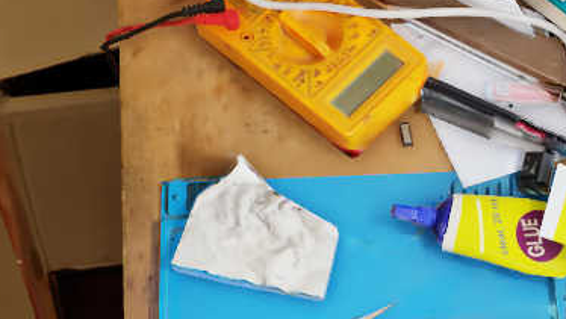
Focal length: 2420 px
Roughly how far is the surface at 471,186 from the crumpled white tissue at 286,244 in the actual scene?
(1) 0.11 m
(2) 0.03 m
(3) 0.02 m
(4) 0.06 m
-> 1
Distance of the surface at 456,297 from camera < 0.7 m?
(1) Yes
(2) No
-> 2
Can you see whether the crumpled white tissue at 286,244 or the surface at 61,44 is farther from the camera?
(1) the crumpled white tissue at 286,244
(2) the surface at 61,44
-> 2
